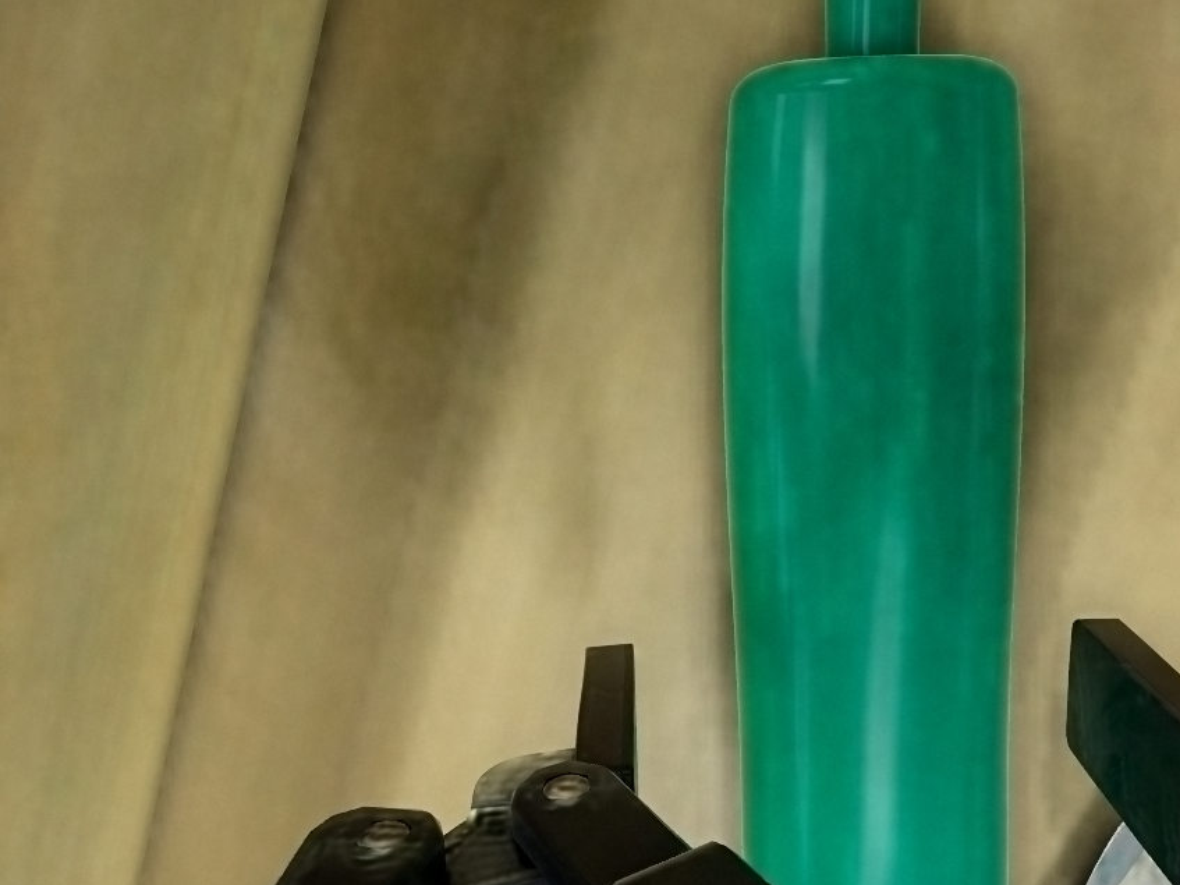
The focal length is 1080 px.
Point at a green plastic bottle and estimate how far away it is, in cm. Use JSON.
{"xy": [913, 756], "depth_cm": 16.7}
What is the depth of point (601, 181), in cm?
17.6
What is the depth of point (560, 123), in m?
0.17
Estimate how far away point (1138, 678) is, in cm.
14.2
